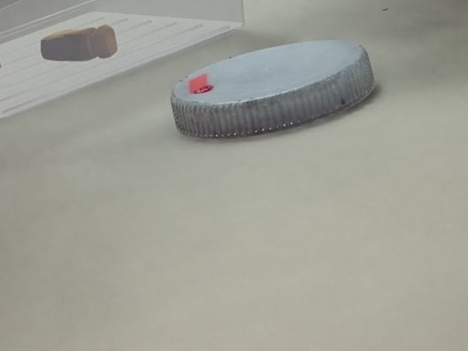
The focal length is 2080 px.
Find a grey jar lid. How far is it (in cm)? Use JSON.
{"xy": [206, 96], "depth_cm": 50.4}
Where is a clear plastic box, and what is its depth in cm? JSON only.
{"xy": [94, 11], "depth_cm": 57.3}
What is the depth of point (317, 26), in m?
0.59
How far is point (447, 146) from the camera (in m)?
0.45
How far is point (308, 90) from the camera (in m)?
0.49
